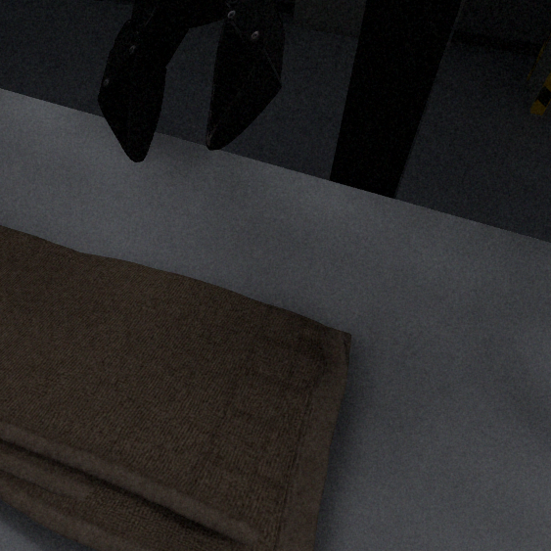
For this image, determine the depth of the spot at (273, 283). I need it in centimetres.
34.7
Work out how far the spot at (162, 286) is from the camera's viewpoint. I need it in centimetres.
30.5
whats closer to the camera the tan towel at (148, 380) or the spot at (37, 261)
tan towel at (148, 380)
